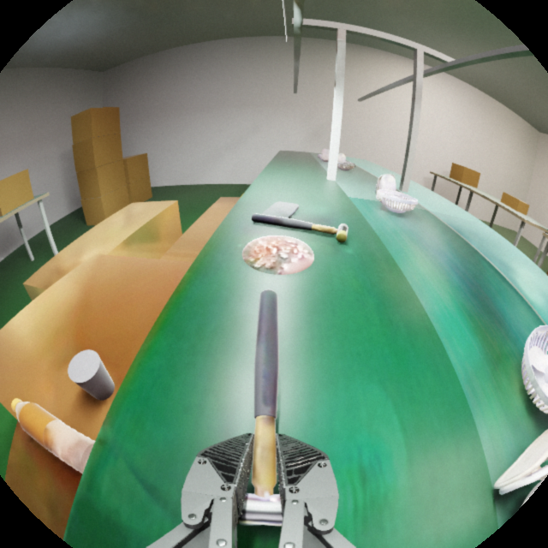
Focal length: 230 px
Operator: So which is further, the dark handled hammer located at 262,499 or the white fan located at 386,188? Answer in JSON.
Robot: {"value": "white fan"}
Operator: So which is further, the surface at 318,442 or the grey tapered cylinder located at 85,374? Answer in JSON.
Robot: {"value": "grey tapered cylinder located at 85,374"}
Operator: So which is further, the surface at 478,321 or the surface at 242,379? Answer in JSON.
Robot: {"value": "surface at 478,321"}
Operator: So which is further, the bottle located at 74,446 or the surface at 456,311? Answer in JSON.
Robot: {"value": "surface at 456,311"}
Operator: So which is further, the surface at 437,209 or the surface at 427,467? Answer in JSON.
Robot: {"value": "surface at 437,209"}
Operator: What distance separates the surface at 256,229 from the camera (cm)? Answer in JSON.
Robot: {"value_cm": 52.4}
